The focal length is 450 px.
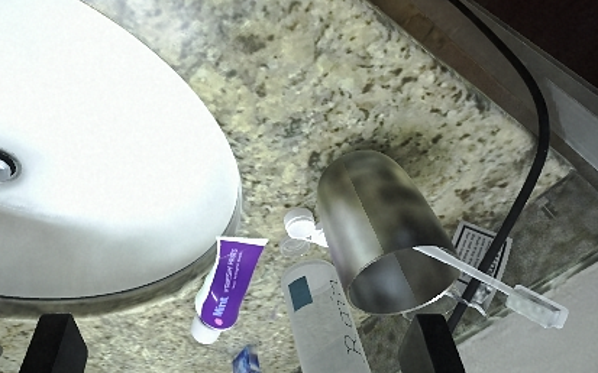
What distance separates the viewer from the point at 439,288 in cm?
34.4

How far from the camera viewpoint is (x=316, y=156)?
37.3 cm

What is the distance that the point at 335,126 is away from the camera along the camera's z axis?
0.356m

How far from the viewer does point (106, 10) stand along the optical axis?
257mm

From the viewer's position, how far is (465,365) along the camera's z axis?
1.559ft

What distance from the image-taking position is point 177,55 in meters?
0.287

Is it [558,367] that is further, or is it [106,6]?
[558,367]

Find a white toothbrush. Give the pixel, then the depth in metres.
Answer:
(546, 313), 0.249 metres

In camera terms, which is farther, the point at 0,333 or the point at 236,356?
the point at 236,356

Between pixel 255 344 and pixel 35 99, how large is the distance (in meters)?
0.384

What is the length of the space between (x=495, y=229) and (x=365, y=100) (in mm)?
233

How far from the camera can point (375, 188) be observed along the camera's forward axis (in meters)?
0.331

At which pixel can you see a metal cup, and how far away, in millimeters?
[371,211], 318 millimeters

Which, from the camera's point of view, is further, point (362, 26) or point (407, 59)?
point (407, 59)

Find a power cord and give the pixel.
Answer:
(475, 242)

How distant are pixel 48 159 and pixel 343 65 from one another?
0.374 meters

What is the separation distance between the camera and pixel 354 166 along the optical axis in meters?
0.354

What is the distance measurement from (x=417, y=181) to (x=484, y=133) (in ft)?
0.218

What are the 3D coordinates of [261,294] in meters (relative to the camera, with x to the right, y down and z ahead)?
(-0.042, 0.117, 0.491)

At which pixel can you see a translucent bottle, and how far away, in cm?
(325,327), 41.1 cm

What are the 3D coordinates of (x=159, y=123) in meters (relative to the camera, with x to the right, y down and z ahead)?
(-0.149, -0.067, 0.465)
